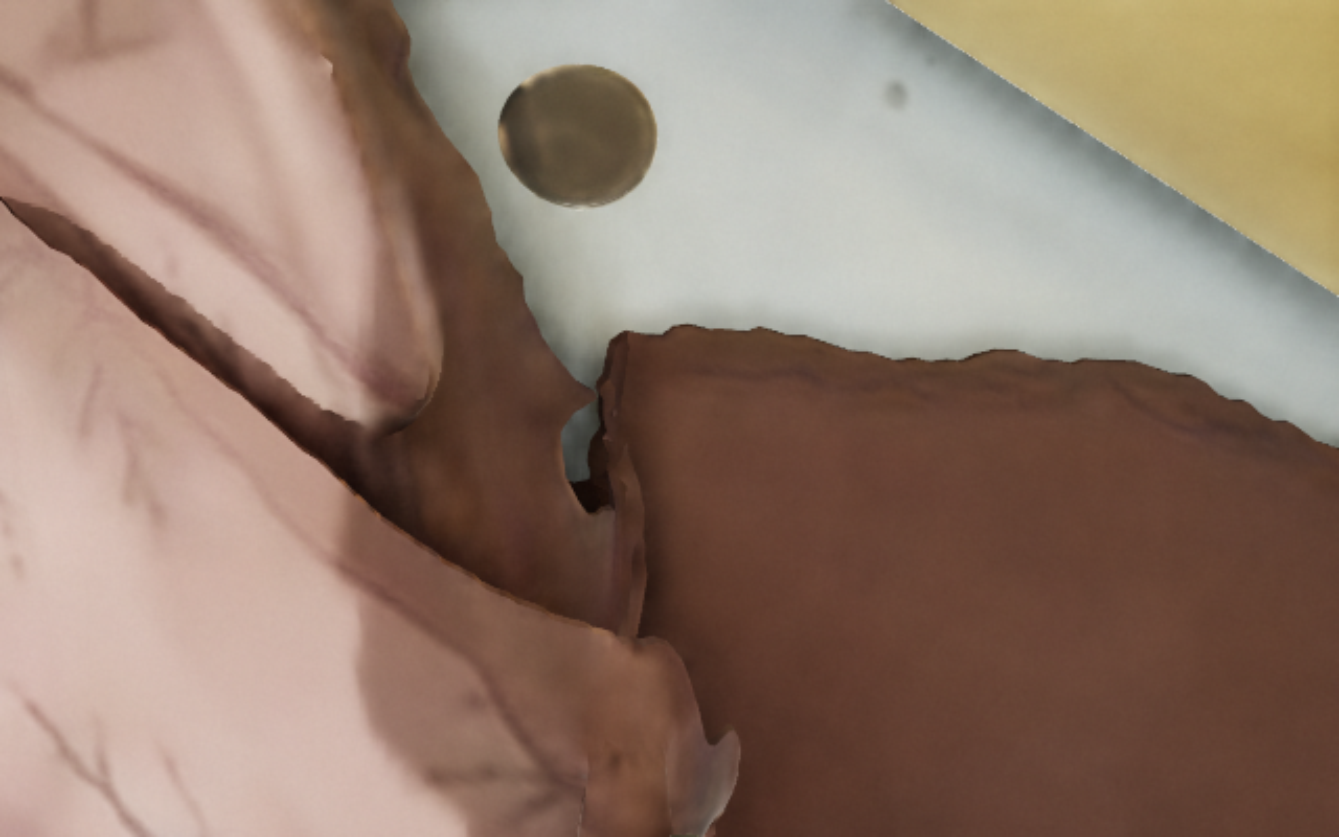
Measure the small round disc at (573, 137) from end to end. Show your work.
True span: about 2.6 cm
Endpoints: (500, 145), (656, 128)
Apparent span = sqrt((656 - 500)^2 + (145 - 128)^2) = 157 px
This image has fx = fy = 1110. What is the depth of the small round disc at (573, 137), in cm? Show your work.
Distance from the camera = focal length * true span / apparent span = 1110 * 2.6 / 157 = 18.4 cm
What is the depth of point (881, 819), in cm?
17.0
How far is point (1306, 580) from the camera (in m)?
0.173
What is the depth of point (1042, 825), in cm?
17.0
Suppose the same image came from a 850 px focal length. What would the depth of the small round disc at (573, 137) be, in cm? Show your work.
Distance from the camera = focal length * true span / apparent span = 850 * 2.6 / 157 = 14.1 cm
